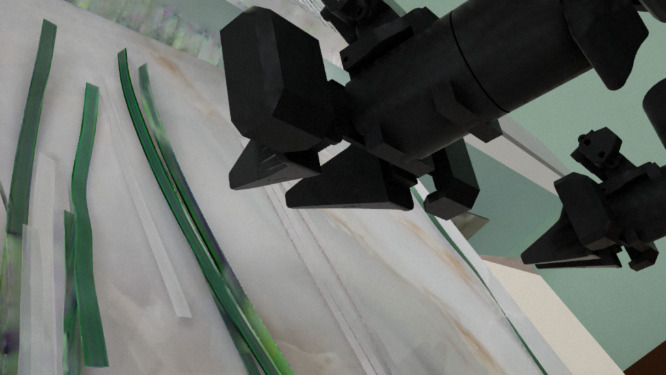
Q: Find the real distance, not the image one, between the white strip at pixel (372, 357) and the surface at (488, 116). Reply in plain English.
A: The white strip at pixel (372, 357) and the surface at (488, 116) sit about 0.199 m from each other.
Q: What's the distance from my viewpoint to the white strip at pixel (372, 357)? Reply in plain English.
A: From where the picture was taken, the white strip at pixel (372, 357) is about 0.428 m away.
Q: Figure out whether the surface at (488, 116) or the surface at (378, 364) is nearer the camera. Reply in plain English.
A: Weighing the surface at (378, 364) against the surface at (488, 116) for camera distance, the nearer is the surface at (488, 116).
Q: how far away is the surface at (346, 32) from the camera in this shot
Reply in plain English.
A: The range from the camera to the surface at (346, 32) is 0.343 m.
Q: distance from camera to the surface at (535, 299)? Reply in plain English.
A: The camera is separated from the surface at (535, 299) by 1.087 m.
